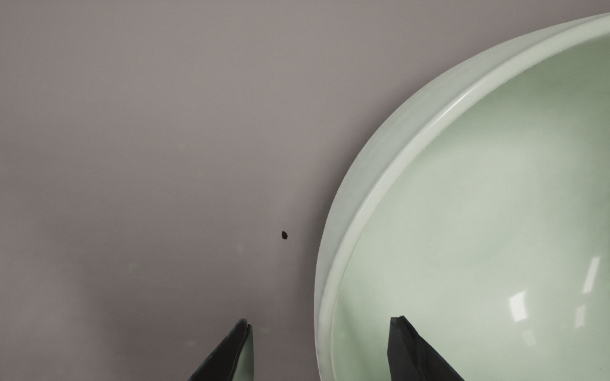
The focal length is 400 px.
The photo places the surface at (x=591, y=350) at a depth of 0.14 m.
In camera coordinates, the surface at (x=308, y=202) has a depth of 0.14 m.
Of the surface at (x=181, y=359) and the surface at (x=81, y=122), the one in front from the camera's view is the surface at (x=81, y=122).
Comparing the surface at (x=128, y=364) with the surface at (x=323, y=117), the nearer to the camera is the surface at (x=323, y=117).
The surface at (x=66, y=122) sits 0.11 m from the camera.
